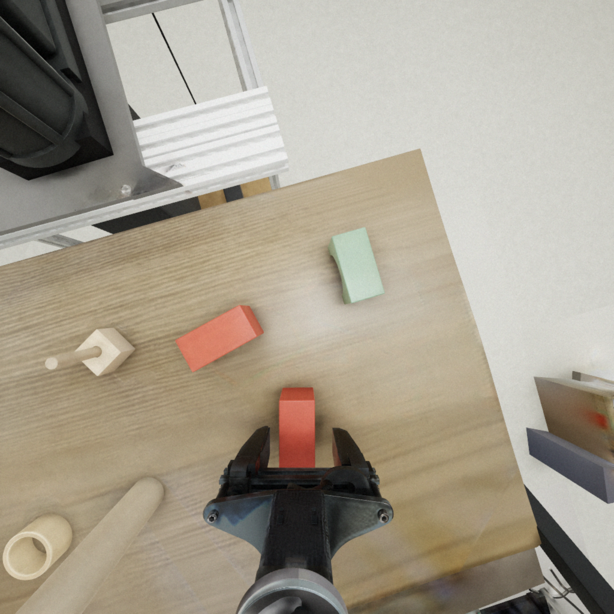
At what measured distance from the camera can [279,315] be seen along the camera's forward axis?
201 mm

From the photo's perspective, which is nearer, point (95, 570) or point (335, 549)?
point (335, 549)

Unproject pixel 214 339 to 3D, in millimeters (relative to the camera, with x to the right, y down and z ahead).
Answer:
(-76, 26, 168)

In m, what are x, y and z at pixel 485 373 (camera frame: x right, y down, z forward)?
(0.178, 0.066, 0.204)

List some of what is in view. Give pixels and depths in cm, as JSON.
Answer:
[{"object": "red arch", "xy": [212, 334], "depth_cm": 16.8}, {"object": "light wooden ring", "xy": [33, 563], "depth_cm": 18.4}, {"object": "green arch", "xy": [354, 281], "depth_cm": 17.3}, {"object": "wooden cylinder", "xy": [108, 536], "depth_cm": 14.7}]

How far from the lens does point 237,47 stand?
0.766ft

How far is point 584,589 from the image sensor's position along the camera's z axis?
0.17m

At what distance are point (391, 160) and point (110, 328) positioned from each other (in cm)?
31.8

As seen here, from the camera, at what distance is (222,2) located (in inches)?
9.22

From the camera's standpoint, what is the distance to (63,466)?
194 millimetres

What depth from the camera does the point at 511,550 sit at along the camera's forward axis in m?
0.20

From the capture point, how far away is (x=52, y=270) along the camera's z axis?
0.20 metres

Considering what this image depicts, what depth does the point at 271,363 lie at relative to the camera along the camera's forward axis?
0.20m

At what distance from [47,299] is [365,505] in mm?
315

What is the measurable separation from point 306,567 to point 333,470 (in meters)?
0.05

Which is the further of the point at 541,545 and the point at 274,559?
the point at 541,545

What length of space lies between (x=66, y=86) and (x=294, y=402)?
321 mm

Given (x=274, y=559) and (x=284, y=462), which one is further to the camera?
(x=284, y=462)
